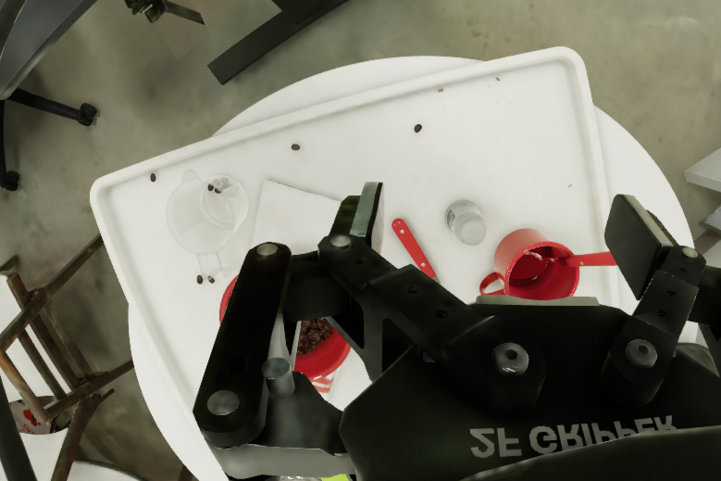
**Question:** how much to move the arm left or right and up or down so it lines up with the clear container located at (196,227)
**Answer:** left: 30.0 centimeters, down: 17.4 centimeters

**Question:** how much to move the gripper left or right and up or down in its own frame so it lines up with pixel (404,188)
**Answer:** left: 5.5 centimeters, down: 15.4 centimeters

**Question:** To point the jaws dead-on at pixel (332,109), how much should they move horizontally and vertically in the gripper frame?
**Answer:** left: 13.3 centimeters, down: 5.6 centimeters

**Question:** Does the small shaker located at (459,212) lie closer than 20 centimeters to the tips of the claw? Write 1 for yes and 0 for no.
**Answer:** 0

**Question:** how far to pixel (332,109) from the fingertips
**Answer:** about 35.2 centimeters

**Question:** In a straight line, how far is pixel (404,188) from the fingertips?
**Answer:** about 36.2 centimeters

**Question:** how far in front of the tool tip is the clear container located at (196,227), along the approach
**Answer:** about 25.7 centimeters

